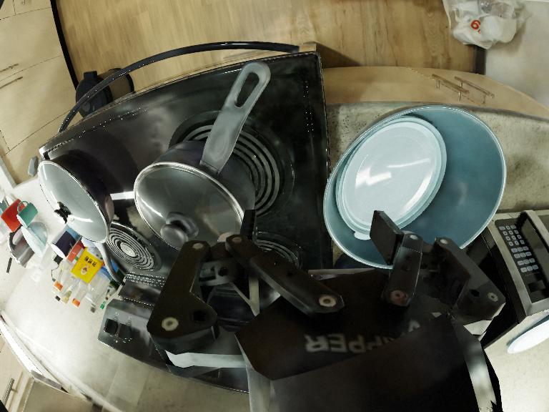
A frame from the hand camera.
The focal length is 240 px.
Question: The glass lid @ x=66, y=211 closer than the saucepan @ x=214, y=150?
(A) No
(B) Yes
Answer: (A)

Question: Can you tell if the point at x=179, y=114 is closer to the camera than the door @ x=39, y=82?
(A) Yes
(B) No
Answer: (A)

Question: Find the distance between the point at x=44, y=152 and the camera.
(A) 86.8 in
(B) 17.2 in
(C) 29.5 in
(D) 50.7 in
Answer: (B)

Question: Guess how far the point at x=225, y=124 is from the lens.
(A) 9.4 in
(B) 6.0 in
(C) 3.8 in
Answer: (A)

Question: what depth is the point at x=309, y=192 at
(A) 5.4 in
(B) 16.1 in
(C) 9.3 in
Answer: (B)

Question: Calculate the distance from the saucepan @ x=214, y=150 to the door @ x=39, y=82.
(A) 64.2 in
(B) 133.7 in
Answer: (A)

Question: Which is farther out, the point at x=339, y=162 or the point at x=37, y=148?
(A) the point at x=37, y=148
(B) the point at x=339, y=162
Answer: (A)

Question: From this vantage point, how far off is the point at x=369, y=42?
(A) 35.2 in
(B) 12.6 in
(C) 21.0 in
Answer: (A)

